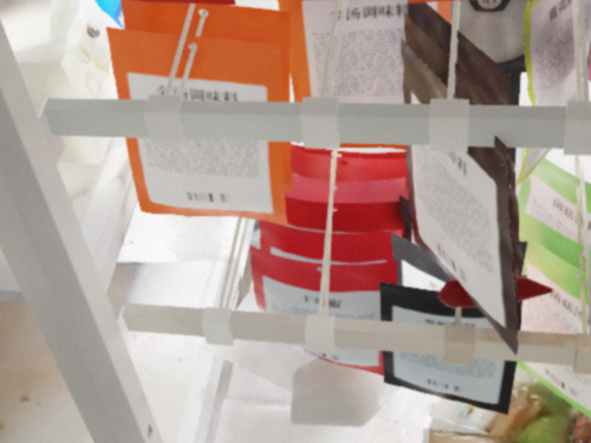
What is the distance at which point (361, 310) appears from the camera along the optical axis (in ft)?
3.57

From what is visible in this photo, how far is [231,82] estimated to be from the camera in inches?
34.22

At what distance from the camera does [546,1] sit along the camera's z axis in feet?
2.83

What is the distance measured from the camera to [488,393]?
1113 mm

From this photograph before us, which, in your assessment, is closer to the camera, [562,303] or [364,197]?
[562,303]

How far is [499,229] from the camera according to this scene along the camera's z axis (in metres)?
0.80

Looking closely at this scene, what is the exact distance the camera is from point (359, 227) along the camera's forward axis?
111.6 cm

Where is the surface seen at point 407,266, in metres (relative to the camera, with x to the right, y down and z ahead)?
(0.114, 0.046, 1.071)

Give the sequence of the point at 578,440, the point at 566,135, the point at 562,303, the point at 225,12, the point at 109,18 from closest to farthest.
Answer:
the point at 566,135 < the point at 225,12 < the point at 109,18 < the point at 562,303 < the point at 578,440

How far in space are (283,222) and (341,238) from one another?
84 mm

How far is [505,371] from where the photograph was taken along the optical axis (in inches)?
42.56

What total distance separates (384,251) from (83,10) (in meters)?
0.40

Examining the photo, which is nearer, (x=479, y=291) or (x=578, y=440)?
(x=479, y=291)

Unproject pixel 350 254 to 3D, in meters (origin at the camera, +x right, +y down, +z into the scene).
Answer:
(0.057, 0.035, 1.091)

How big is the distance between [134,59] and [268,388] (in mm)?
620

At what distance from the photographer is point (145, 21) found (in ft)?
2.94

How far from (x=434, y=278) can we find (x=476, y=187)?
0.26 metres
